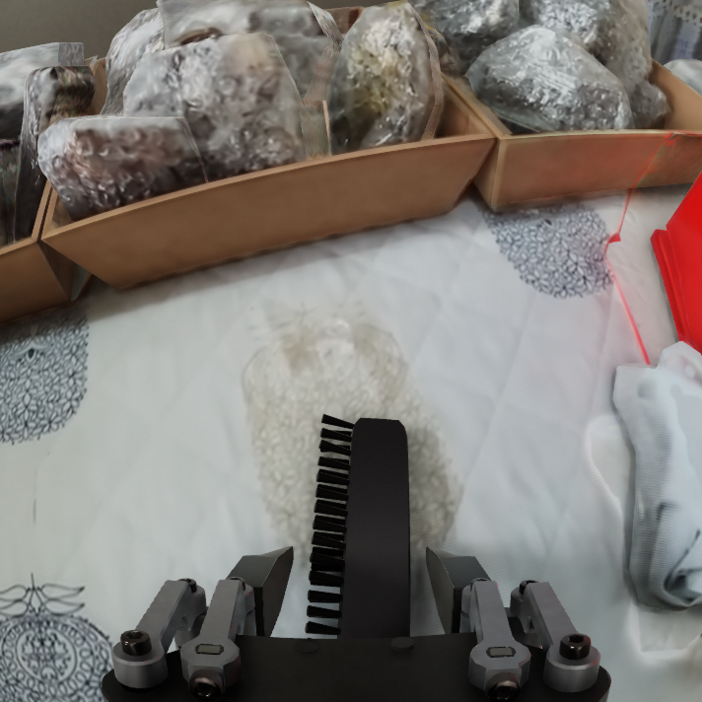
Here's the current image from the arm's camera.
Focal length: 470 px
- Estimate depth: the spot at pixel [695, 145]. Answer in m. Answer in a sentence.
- The depth of the spot at pixel [695, 145] is 0.256m.
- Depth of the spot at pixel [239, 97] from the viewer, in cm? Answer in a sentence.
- The spot at pixel [239, 97] is at a depth of 18.8cm.
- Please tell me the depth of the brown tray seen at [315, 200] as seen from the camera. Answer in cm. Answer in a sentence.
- From where the picture was taken, the brown tray seen at [315, 200] is about 23.8cm away.
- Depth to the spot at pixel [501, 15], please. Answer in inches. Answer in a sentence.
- The spot at pixel [501, 15] appears at a camera distance of 11.3in.
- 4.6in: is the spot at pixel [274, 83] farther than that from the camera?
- yes
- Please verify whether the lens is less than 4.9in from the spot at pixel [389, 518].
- no
